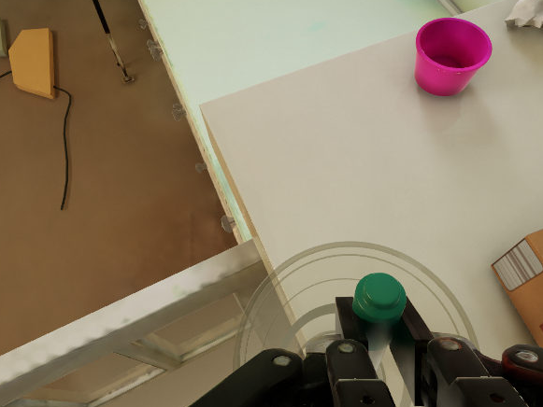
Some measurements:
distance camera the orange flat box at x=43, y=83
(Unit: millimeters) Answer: About 1806 mm.
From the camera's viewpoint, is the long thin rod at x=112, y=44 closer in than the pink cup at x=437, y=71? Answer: No.
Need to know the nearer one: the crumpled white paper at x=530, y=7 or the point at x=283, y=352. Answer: The point at x=283, y=352.
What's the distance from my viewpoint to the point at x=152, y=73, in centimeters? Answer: About 184 cm.
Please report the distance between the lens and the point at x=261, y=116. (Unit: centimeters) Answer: About 34 cm.
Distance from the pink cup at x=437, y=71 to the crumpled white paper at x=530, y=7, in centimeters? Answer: About 11 cm.
